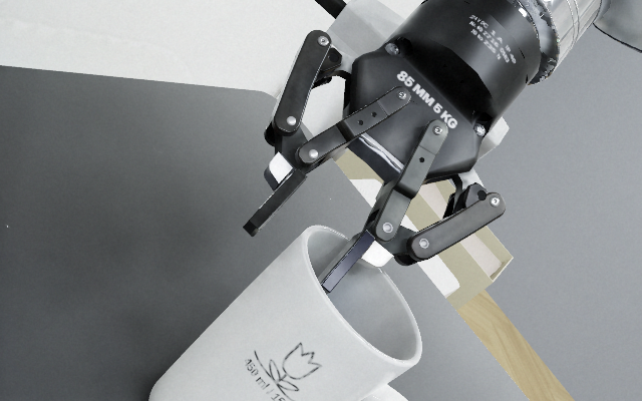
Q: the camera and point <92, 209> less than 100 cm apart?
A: Yes.
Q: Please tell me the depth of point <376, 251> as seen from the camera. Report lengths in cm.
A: 38.9 cm.
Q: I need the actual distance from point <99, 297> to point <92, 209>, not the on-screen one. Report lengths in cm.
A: 7.5 cm.
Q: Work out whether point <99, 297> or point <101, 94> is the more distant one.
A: Point <101, 94>.
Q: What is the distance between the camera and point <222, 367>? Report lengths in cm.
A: 37.9 cm.
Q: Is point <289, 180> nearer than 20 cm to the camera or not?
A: No.
